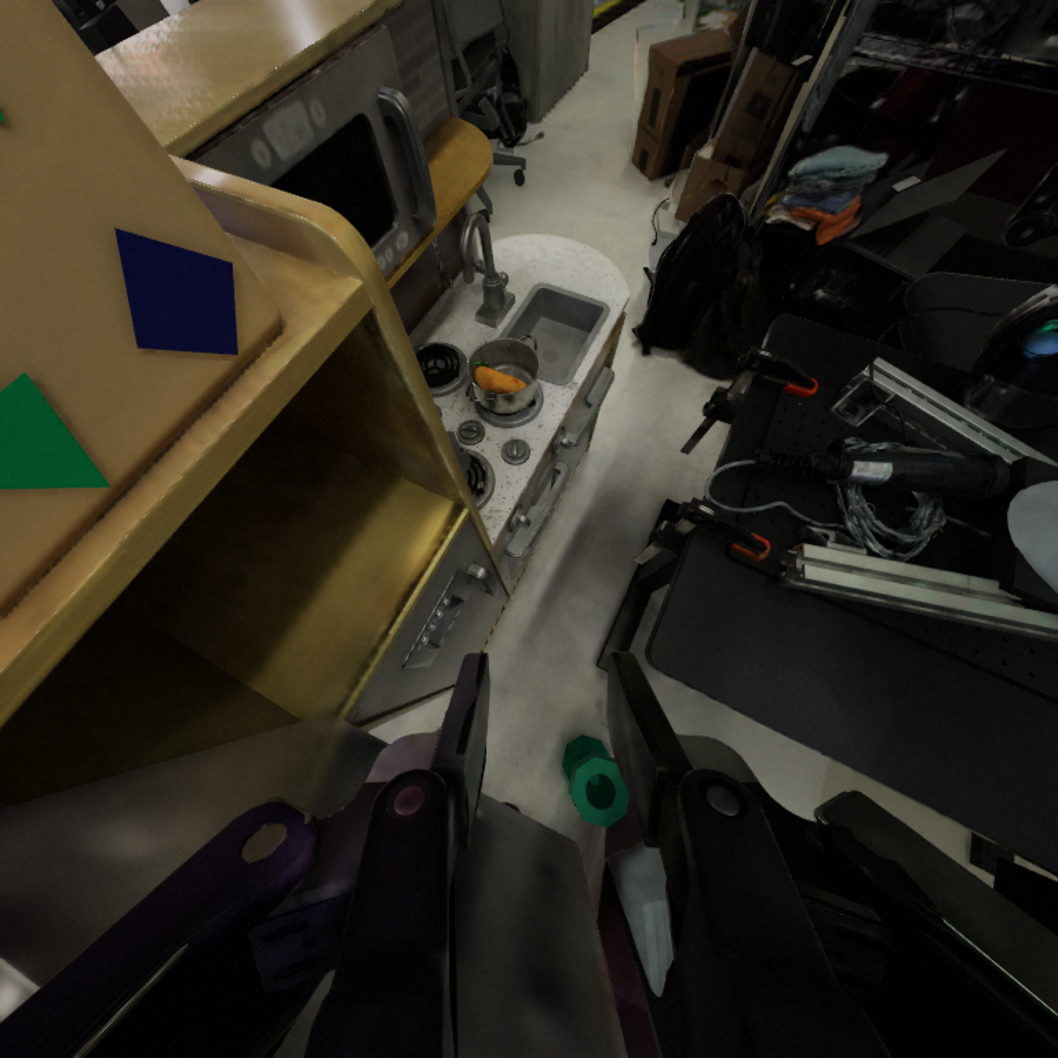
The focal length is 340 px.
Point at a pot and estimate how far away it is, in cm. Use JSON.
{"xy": [500, 354], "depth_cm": 65.0}
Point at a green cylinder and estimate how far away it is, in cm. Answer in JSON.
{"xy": [594, 794], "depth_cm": 79.5}
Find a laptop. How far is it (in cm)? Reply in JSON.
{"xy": [915, 232], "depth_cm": 100.1}
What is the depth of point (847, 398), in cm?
47.1
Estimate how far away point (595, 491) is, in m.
1.23
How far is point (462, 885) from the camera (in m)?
0.18
